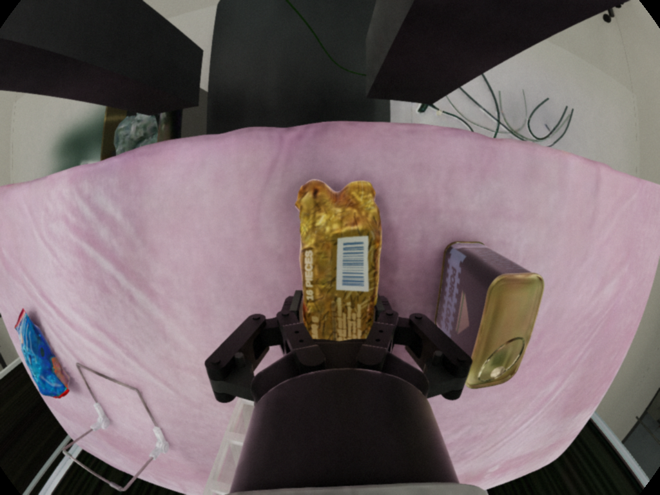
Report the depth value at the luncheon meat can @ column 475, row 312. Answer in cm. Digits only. 16.5
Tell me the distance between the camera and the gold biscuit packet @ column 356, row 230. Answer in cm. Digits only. 16.6
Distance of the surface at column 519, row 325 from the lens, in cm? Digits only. 15.5
